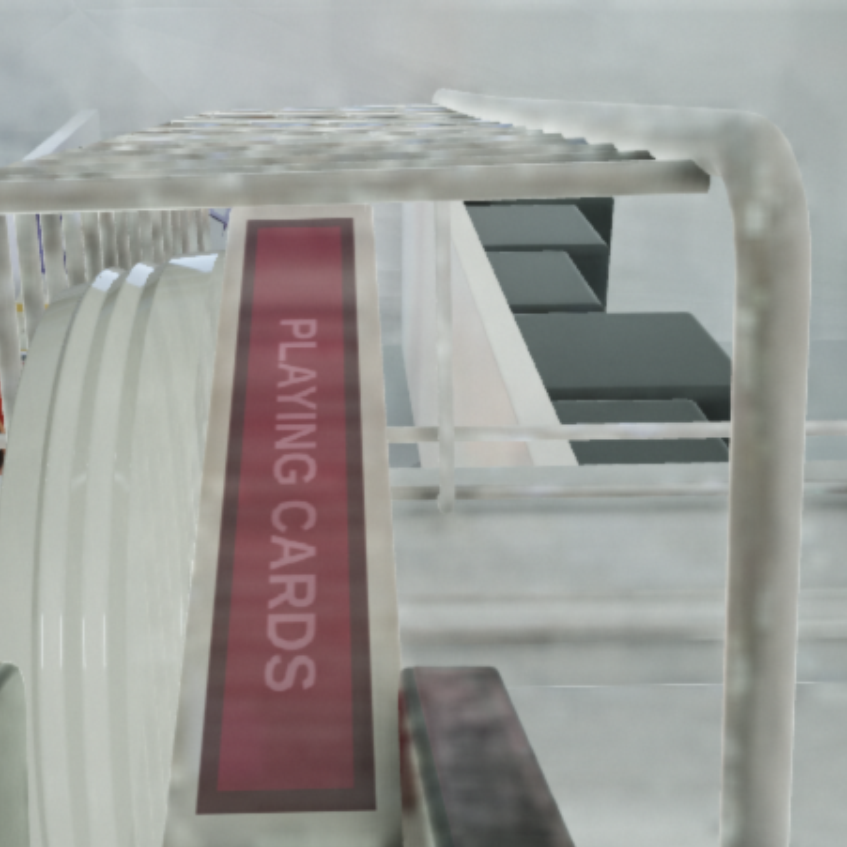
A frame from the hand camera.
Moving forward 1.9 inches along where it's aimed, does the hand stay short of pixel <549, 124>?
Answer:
Yes
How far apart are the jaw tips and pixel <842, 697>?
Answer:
8.6 inches
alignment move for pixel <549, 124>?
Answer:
Right 1.3 inches, up 2.1 inches
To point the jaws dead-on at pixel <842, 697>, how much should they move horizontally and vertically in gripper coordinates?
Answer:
Right 4.5 inches, down 2.1 inches
